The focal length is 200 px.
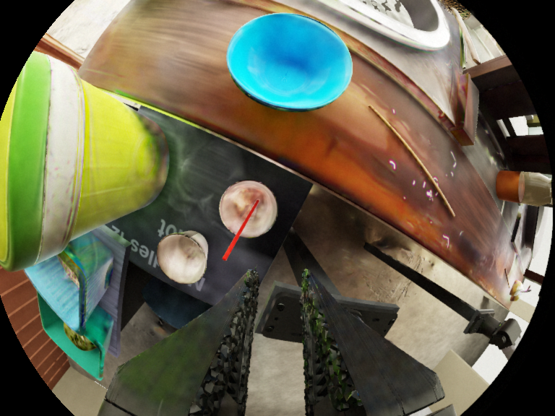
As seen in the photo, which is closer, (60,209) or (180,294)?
(60,209)

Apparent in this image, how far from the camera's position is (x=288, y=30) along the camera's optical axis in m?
0.158

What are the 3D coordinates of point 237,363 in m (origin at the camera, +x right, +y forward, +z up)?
(-0.016, 0.064, -0.064)

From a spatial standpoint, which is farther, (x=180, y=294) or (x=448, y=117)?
(x=180, y=294)

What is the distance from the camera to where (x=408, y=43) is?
19.4cm

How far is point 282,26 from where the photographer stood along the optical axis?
152 millimetres

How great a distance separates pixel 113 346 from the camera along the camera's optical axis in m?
0.343

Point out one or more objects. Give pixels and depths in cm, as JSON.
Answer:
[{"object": "yellow-green container", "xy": [130, 160], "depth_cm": 20.2}, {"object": "blue bowl", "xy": [306, 67], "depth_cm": 19.0}, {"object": "wooden chopstick", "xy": [389, 126], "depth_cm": 21.9}, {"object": "small white cup", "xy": [189, 262], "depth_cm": 36.6}]

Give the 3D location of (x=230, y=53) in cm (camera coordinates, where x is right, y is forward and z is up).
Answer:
(-4.3, 14.3, 14.2)

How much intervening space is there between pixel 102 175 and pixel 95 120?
0.193 feet

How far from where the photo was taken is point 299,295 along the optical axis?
0.727 ft

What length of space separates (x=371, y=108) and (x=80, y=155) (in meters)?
0.319

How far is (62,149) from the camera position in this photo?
3.37 inches

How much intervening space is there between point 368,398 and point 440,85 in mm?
393

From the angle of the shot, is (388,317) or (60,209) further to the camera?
(388,317)

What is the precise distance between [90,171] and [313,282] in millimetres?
212

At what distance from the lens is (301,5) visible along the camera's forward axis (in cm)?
17.4

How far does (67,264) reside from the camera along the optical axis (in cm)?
17.6
